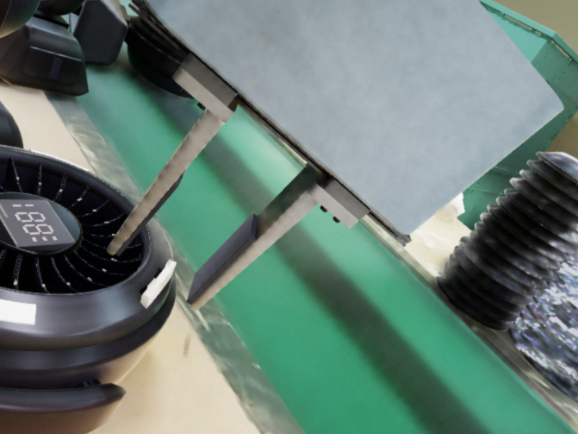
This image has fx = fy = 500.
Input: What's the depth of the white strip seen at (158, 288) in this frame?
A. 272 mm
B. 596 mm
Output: A. 272 mm
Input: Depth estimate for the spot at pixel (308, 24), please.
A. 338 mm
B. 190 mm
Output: B. 190 mm
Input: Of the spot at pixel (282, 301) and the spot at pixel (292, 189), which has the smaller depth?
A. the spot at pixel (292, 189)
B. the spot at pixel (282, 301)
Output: A. the spot at pixel (292, 189)
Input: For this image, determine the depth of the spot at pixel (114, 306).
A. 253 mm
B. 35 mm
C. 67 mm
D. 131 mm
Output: A. 253 mm
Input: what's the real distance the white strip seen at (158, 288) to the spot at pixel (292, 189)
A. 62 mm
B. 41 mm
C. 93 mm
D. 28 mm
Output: C. 93 mm
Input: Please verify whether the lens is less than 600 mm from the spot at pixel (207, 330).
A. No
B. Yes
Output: B. Yes
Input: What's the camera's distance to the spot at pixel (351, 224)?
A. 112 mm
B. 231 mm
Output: B. 231 mm
